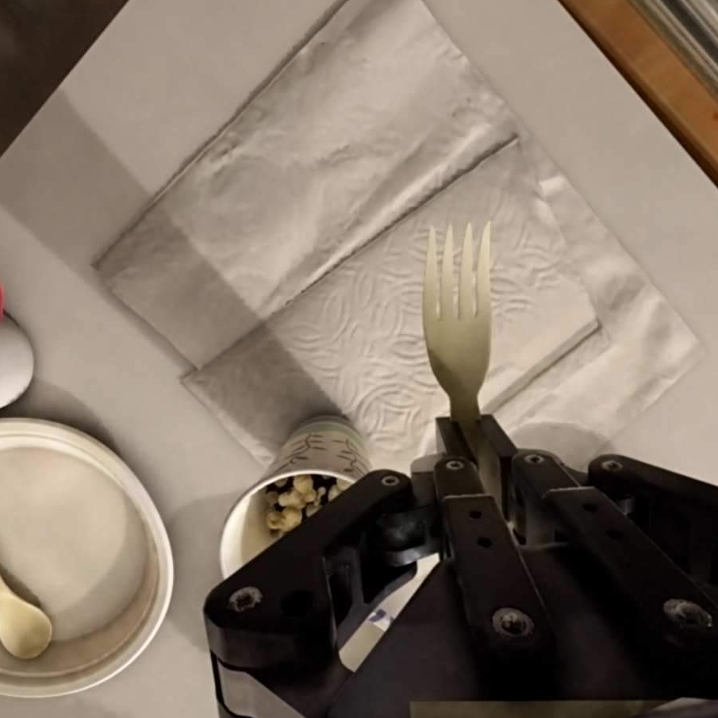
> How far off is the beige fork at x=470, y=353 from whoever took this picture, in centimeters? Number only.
16.0
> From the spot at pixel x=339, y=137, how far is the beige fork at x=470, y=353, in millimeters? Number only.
199
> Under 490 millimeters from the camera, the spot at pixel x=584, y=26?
Yes.
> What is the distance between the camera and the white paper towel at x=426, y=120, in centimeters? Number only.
28.2
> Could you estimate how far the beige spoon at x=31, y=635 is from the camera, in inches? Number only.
14.3
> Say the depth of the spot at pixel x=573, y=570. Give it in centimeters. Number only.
8.4
